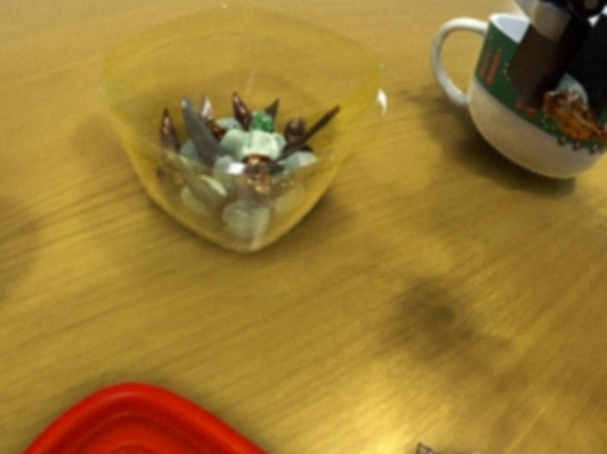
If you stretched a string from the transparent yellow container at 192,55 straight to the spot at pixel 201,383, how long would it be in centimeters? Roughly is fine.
About 17 cm.
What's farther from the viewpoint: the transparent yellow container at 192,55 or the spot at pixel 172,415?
The transparent yellow container at 192,55.
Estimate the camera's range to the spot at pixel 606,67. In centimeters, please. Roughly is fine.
About 12 cm.
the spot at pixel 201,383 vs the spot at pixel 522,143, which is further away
The spot at pixel 522,143.
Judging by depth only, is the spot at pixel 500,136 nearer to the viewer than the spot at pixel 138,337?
No.
